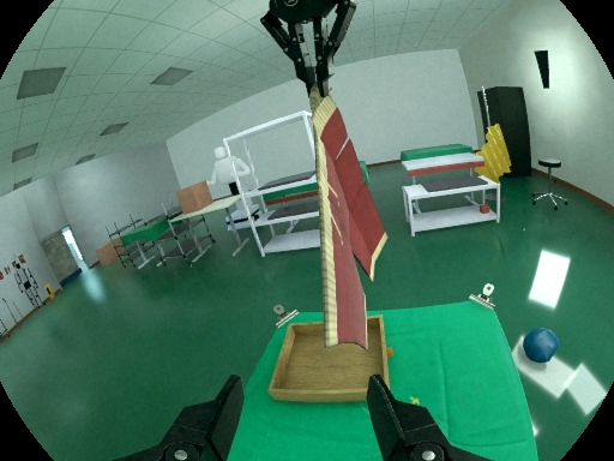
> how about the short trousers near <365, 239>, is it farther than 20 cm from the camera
Yes.
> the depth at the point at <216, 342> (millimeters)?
1560 mm.
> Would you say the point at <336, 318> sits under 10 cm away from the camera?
No.
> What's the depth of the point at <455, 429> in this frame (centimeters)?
23.7 cm.
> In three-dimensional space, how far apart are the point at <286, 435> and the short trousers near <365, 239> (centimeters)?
41.2 cm.
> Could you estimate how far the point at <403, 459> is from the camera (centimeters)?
4.4 cm.
